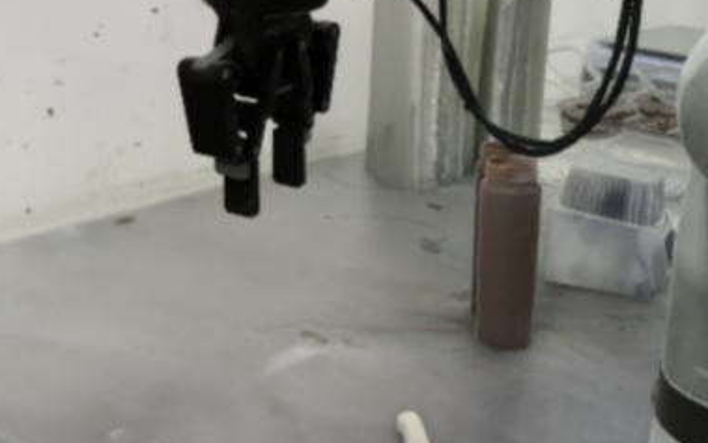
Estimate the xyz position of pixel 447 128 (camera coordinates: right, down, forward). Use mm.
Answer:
(140, -141, 1461)

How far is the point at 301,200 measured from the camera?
4.628ft

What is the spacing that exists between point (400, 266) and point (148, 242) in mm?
330

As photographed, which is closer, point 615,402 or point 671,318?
point 671,318

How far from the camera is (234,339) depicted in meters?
0.999

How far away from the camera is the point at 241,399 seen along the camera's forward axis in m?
0.888

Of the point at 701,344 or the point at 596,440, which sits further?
the point at 596,440

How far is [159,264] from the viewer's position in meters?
1.185

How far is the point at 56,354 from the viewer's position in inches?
38.09

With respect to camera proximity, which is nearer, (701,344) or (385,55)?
(701,344)

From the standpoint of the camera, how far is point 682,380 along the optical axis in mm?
621

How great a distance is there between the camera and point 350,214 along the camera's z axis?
1358 millimetres

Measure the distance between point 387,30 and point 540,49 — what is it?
0.246 m

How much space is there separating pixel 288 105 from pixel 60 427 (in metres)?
0.400

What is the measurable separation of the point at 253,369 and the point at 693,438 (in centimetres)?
44.6

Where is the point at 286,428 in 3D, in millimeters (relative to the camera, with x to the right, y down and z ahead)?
(-58, 176, 841)

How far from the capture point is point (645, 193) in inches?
42.42

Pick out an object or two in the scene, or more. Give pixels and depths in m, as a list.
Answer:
- open brown bottle (510, 185): 0.919 m
- clear plastic container (574, 204): 1.113 m
